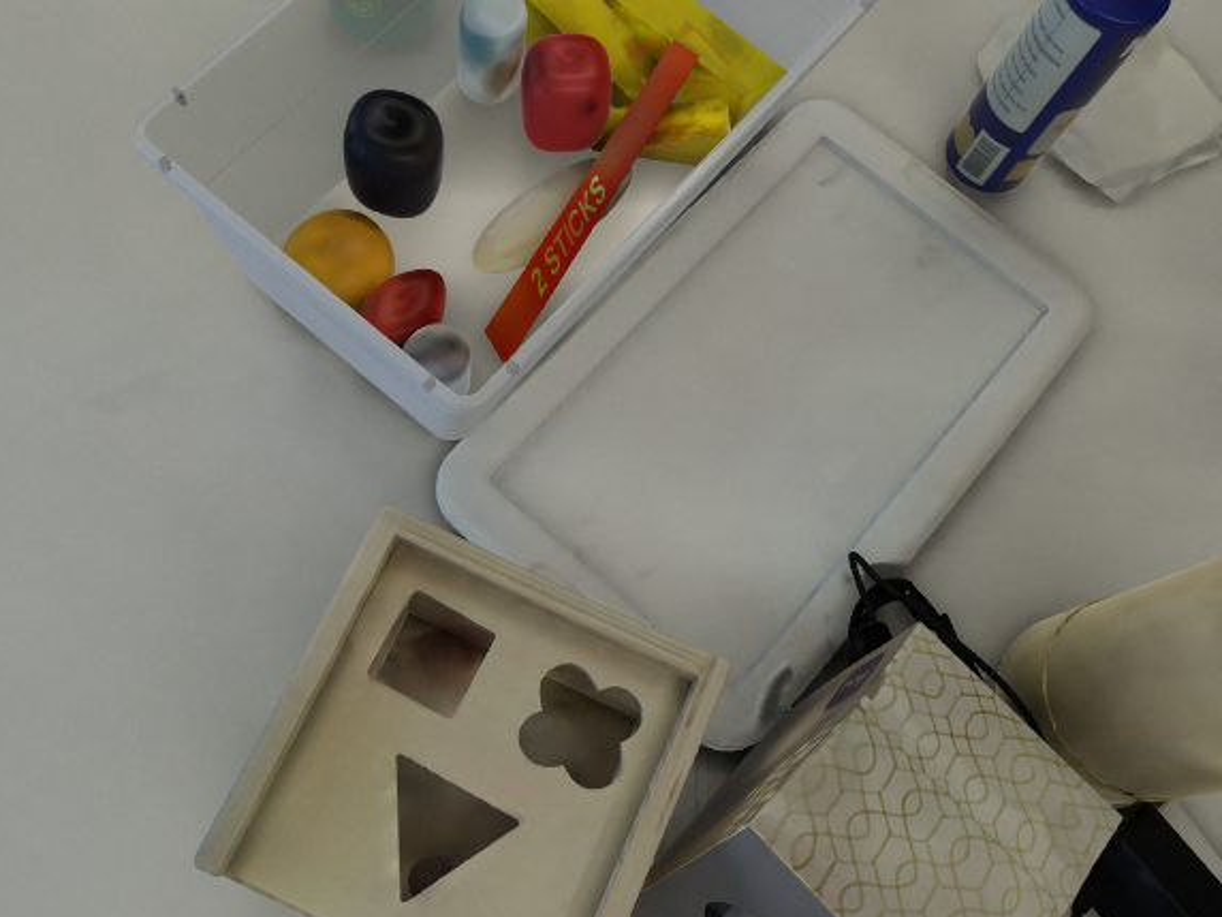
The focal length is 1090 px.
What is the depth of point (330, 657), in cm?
37.9
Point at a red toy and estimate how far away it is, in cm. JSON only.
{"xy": [558, 84], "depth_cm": 56.0}
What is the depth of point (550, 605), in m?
0.390
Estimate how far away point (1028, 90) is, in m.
0.552
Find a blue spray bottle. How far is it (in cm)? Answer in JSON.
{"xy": [1075, 50], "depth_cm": 51.9}
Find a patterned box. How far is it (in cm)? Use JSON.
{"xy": [958, 811], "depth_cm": 39.6}
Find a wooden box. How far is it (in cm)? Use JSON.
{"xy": [509, 744], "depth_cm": 38.6}
